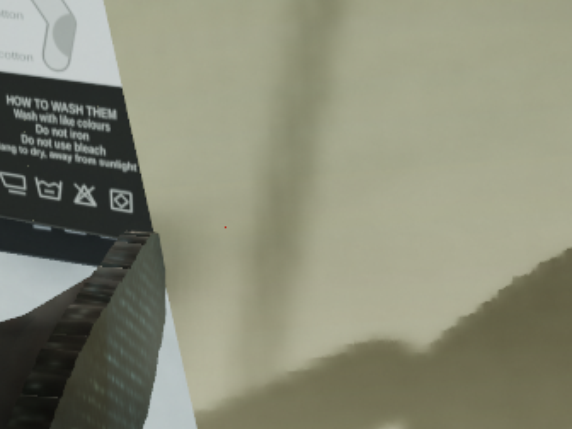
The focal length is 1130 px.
The depth of the spot at (x=128, y=55) is 122 millimeters.
The camera depth at the spot at (x=503, y=317) is 141 millimeters.
Of the spot at (x=537, y=155) and the spot at (x=31, y=232), the one sitting further away is the spot at (x=31, y=232).
The z-distance from the camera to the spot at (x=200, y=208) is 133 millimeters.
